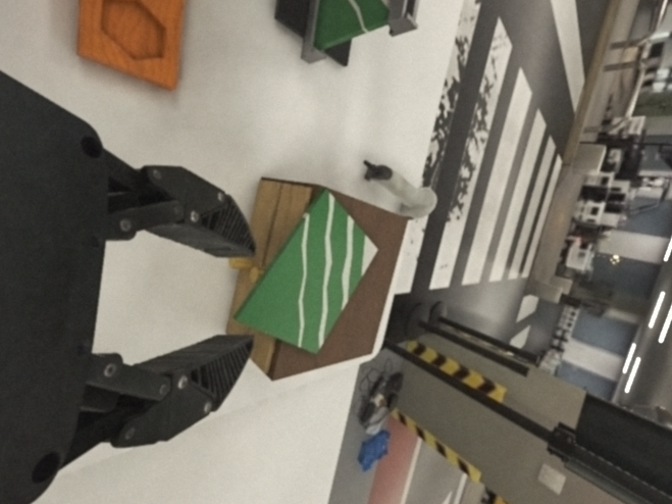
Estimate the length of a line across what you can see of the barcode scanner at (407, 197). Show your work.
True span ≈ 14.5 cm
Endpoints: (365, 175), (432, 211)
Span in pixels = √((432 − 365)² + (211 − 175)²) = 76 px
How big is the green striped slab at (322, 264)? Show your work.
True span ≈ 14.9 cm
Endpoints: (273, 336), (353, 221)
Span in pixels = √((353 − 273)² + (336 − 221)²) = 140 px
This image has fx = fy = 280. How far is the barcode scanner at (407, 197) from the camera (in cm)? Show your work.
Distance = focal length × true span / span in pixels = 280 × 14.5 / 76 = 53.4 cm
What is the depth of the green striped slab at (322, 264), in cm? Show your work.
Distance = focal length × true span / span in pixels = 280 × 14.9 / 140 = 29.8 cm
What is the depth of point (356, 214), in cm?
33.3
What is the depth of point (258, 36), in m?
0.321
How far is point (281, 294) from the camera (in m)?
0.274
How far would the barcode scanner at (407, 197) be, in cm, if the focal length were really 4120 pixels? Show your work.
Distance = focal length × true span / span in pixels = 4120 × 14.5 / 76 = 786.1 cm
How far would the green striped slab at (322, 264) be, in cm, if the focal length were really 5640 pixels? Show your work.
Distance = focal length × true span / span in pixels = 5640 × 14.9 / 140 = 600.3 cm
